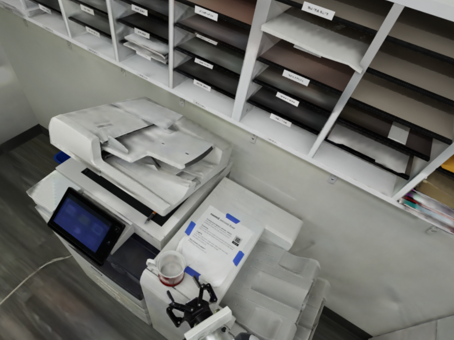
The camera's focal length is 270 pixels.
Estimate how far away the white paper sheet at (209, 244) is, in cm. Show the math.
True size: about 23.7 cm
Endpoints: (185, 230), (238, 262)
Size in pixels = sqrt((238 - 185)^2 + (262 - 230)^2) = 62 px
Distance = focal length * true size / size in pixels = 270 * 23.7 / 62 = 103.2 cm
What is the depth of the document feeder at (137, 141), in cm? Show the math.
True size: about 53.9 cm
Endpoints: (86, 108), (203, 184)
Size in pixels = sqrt((203 - 86)^2 + (184 - 108)^2) = 140 px
Distance = focal length * true size / size in pixels = 270 * 53.9 / 140 = 104.0 cm
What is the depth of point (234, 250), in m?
1.011
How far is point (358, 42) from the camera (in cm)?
62.6
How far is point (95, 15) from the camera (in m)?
1.003
